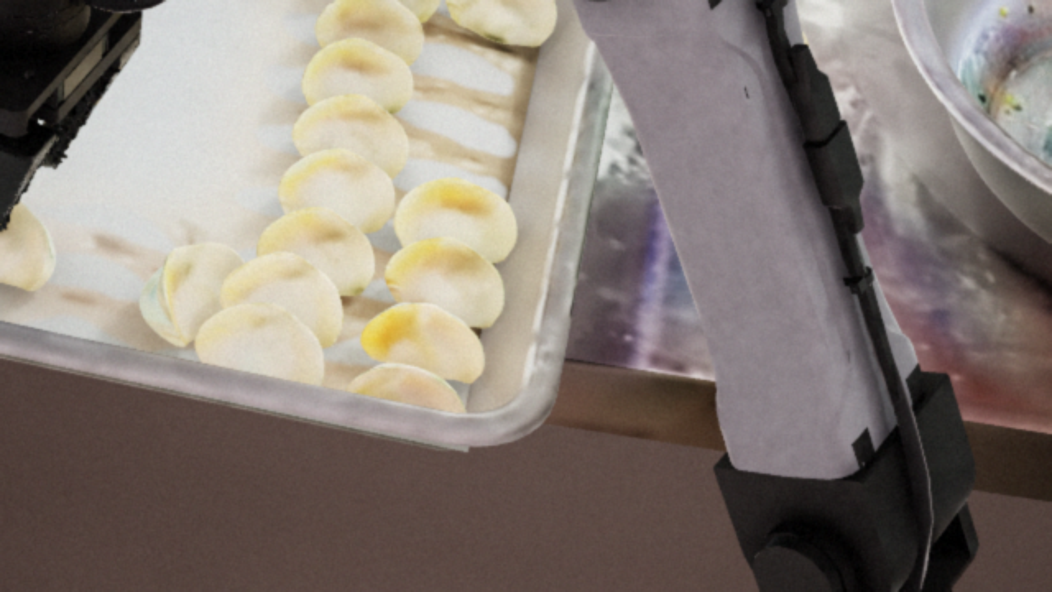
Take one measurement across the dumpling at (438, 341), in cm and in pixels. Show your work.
Real size ≈ 4.8 cm
Edge pixels: (368, 322), (483, 353)
Size in pixels = √((483 - 368)² + (353 - 322)²) = 119 px
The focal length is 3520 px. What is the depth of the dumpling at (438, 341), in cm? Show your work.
Distance = focal length × real size / size in pixels = 3520 × 4.8 / 119 = 142.0 cm
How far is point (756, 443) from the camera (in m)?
1.22
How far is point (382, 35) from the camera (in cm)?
156.5
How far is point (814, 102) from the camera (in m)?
1.16
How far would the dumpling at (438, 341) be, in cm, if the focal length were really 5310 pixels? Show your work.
Distance = focal length × real size / size in pixels = 5310 × 4.8 / 119 = 214.2 cm
